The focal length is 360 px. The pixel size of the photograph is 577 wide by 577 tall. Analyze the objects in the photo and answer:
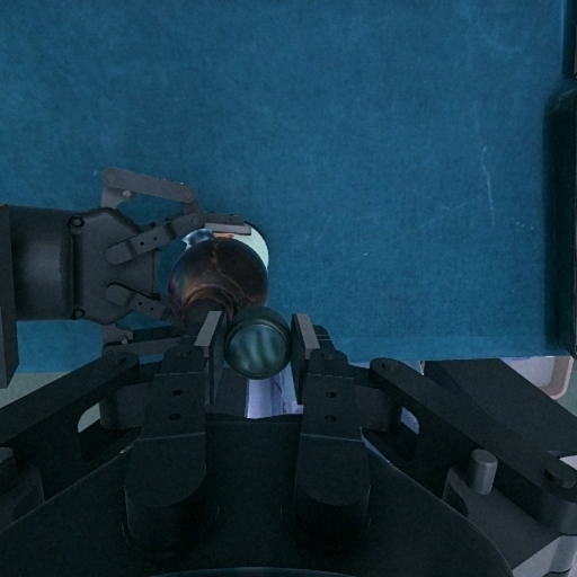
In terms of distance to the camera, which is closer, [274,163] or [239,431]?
[239,431]

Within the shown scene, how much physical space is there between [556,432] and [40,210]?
653 mm

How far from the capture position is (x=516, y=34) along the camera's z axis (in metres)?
0.331

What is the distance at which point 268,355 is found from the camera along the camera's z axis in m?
0.150

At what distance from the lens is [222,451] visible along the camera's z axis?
0.074m

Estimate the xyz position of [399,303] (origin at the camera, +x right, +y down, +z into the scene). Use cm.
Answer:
(12.2, 1.7, 39.9)

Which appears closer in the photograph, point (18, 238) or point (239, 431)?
point (239, 431)

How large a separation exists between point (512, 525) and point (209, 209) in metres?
0.337

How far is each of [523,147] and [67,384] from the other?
426 millimetres

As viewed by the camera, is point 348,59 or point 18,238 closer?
point 18,238

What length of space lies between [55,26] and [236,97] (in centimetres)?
15.8

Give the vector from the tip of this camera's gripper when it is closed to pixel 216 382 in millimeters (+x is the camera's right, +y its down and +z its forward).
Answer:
(-14, 13, -21)

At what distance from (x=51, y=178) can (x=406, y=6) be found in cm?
35.7

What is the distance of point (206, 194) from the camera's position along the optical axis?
13.93 inches

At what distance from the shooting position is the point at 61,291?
21.8 cm

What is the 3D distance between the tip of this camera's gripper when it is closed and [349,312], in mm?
258

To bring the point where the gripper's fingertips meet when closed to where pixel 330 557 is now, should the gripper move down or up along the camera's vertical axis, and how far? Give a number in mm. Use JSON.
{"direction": "down", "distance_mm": 19}

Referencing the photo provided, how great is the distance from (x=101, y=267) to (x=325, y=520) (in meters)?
0.238

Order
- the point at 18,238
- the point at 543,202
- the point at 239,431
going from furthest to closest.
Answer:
the point at 543,202, the point at 18,238, the point at 239,431

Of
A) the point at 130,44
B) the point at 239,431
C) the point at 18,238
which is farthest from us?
the point at 130,44

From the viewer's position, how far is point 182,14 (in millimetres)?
310

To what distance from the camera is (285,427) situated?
82 mm

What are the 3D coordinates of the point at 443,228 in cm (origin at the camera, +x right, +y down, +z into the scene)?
(16.1, -6.3, 37.8)

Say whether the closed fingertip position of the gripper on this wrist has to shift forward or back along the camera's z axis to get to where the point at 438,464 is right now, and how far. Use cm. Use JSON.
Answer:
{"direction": "back", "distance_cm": 6.4}

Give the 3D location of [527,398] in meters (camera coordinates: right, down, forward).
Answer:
(0.391, 0.179, 0.593)

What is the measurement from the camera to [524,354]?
1.401 feet

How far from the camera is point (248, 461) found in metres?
0.072
